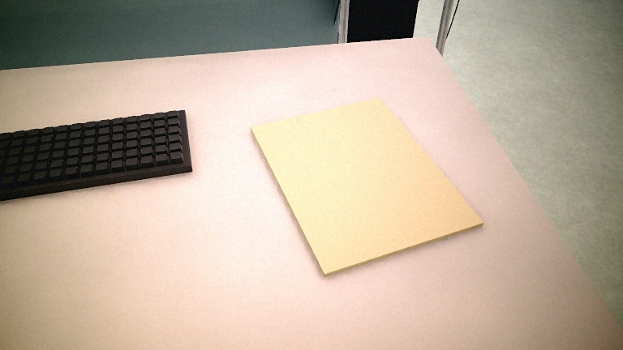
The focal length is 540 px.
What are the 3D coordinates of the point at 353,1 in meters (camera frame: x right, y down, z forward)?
(0.133, -0.555, 1.707)

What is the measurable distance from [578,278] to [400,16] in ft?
4.386

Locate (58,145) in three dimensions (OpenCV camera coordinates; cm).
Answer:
(-34.4, -4.0, 72.7)

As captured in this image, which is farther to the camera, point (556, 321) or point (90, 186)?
point (90, 186)

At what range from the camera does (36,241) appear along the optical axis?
0.632 meters

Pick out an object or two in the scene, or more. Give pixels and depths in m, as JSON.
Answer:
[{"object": "keyboard", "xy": [112, 159], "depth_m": 0.709}]

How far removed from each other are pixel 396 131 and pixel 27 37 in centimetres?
81.9

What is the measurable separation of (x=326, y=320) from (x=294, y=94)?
0.410 metres

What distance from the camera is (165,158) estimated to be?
71.0cm

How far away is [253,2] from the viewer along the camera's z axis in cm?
112.0

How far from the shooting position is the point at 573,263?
0.615 metres

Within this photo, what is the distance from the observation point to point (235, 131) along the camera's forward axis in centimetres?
78.4

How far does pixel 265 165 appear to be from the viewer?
73.1 cm

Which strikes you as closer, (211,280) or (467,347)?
(467,347)

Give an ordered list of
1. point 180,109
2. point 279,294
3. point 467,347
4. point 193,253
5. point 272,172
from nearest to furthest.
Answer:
point 467,347 → point 279,294 → point 193,253 → point 272,172 → point 180,109

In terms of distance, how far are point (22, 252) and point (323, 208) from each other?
1.165 feet

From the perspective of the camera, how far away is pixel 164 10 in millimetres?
1107

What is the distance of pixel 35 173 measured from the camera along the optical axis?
2.249 feet
